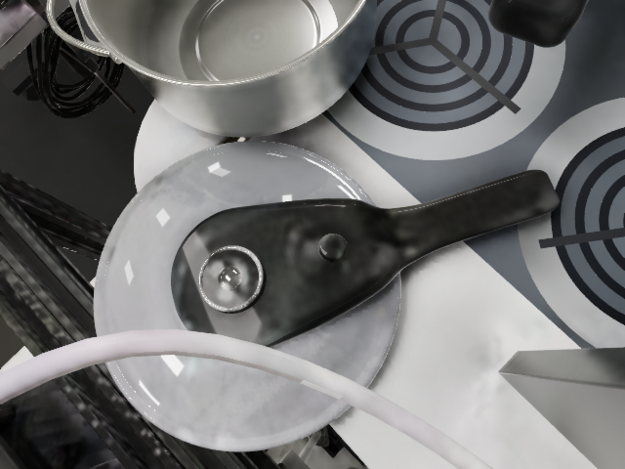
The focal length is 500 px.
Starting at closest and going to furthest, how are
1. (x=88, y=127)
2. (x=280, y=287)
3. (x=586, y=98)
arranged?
(x=280, y=287), (x=586, y=98), (x=88, y=127)

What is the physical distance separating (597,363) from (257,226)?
0.404ft

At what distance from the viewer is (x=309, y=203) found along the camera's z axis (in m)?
0.200

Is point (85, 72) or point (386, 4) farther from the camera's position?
point (85, 72)

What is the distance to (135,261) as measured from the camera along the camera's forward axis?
0.209 m

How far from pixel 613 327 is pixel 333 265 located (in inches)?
4.47

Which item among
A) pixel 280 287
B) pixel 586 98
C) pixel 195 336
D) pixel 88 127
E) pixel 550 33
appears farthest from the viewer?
pixel 88 127

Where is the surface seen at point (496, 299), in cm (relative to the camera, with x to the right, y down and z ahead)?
(7.5, 2.6, 20.5)

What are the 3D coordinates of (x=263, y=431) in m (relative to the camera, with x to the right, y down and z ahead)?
(-0.019, 0.075, 0.192)

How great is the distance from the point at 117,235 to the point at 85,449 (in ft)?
0.637

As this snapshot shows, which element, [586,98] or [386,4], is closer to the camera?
[586,98]

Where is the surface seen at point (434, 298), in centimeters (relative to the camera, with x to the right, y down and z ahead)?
(5.0, 2.6, 20.8)

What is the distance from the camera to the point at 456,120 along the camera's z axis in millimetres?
225

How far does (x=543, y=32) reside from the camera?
0.150m

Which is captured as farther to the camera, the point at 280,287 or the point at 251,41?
the point at 251,41

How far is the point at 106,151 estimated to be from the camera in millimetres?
1819

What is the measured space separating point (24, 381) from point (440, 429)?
0.535 ft

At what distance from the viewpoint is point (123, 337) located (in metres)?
0.078

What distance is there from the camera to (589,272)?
0.204 meters

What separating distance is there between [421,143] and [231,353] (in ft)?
0.543

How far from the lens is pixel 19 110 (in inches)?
74.77

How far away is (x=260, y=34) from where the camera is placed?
0.798ft

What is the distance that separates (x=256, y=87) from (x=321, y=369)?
122mm
